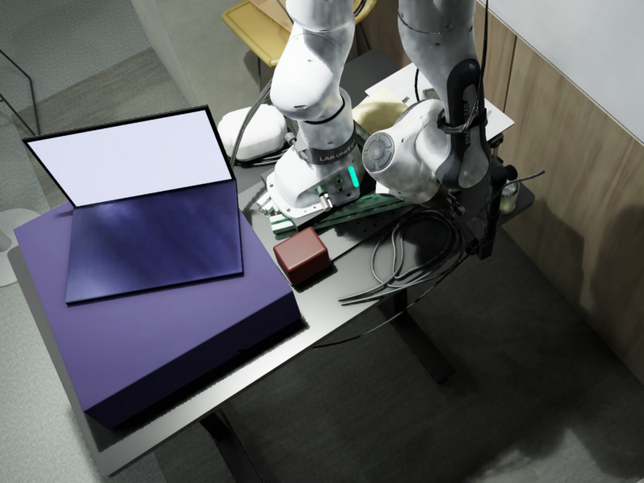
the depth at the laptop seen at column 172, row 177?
1.37 m
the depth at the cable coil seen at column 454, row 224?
1.43 m
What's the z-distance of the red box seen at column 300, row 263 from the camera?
1.34 m
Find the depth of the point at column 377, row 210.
1.45 m
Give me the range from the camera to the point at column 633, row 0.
1.37 m
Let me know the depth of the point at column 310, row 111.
1.12 m
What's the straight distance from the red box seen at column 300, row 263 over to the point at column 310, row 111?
0.35 m
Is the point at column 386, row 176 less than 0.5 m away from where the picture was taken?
Nope
